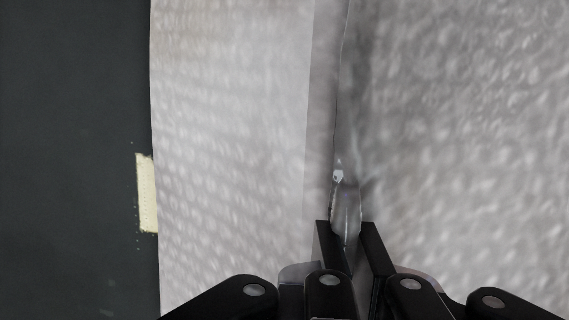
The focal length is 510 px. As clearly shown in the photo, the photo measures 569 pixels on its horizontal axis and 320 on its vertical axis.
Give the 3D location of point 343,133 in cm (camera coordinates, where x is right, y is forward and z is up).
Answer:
(1.9, 16.0, 0.9)

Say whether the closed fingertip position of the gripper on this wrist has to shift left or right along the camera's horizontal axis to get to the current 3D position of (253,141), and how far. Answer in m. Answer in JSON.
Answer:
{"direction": "left", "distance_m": 0.031}

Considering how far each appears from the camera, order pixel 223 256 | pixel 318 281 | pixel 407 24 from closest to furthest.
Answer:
1. pixel 318 281
2. pixel 407 24
3. pixel 223 256

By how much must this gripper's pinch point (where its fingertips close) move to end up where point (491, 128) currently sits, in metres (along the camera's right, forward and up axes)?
(0.056, 0.012, 0.041)

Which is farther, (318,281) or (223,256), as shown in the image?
(223,256)

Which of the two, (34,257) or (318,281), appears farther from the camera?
(34,257)

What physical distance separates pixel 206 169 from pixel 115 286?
0.143m

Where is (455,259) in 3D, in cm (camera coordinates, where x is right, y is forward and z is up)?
(6.7, 19.7, -3.9)

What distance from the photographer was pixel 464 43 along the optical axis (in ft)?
0.552

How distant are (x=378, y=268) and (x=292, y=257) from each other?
64 mm

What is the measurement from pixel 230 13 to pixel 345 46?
0.237ft

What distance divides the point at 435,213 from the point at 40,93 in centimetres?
25.6

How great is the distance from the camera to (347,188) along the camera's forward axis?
0.524 ft

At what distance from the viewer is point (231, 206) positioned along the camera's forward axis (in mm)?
228

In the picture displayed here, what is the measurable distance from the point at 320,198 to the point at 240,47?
0.069m

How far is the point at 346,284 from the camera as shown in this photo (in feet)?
0.397

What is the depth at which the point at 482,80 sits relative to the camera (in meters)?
0.175

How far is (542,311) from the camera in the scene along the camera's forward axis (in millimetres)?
116

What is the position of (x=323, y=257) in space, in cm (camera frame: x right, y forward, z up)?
(1.1, 14.0, -2.7)

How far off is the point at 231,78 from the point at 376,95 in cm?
7.3

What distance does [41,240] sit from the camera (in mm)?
349

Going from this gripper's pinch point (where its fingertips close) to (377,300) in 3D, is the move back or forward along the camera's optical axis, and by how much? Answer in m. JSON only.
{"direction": "back", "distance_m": 0.036}

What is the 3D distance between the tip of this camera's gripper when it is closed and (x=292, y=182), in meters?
0.032

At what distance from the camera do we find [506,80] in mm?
177

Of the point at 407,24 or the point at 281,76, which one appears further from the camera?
the point at 281,76

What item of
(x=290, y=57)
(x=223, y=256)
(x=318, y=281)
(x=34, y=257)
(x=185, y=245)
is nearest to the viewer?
(x=318, y=281)

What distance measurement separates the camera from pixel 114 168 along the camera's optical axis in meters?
0.312
